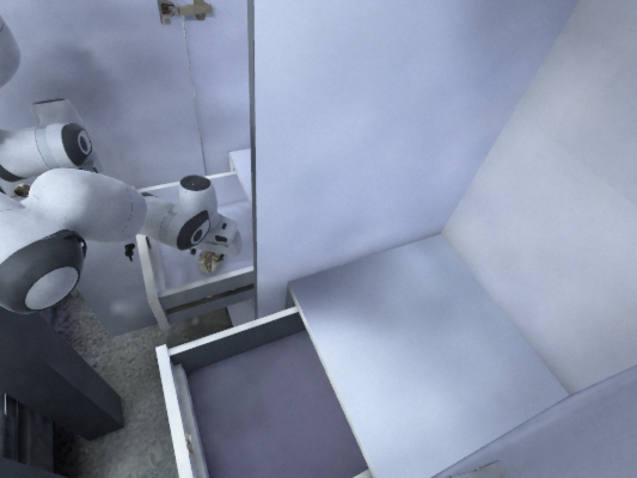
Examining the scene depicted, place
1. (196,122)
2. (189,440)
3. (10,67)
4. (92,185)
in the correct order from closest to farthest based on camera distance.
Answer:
1. (92,185)
2. (10,67)
3. (189,440)
4. (196,122)

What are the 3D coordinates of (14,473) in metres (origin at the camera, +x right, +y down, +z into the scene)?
(-0.623, 0.480, 0.744)

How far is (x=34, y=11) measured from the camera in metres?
0.741

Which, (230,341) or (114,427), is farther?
(114,427)

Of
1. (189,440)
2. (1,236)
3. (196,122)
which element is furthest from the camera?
(196,122)

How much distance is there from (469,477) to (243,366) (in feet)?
2.350

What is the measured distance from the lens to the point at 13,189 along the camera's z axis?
39.42 inches

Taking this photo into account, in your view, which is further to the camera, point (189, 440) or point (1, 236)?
point (189, 440)

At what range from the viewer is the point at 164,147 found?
108.9 centimetres

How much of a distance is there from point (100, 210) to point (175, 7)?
1.832 feet

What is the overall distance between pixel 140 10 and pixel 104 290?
1.072 m

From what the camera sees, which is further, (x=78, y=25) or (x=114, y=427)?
(x=114, y=427)

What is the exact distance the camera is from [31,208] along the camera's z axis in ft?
1.608

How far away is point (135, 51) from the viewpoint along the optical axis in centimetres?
86.9

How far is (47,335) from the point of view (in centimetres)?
107.9

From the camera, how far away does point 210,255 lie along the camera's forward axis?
3.619 feet

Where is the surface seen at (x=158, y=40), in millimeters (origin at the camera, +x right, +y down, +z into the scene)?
(-384, -472, 870)

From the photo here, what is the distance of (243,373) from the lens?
92.7 centimetres

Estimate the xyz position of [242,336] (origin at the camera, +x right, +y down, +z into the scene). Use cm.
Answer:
(-18.7, 23.5, 88.0)

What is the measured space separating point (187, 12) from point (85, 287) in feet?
3.548

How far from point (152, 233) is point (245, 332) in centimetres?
31.5

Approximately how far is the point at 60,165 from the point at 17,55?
0.226 meters

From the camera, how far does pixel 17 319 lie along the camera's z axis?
926 millimetres
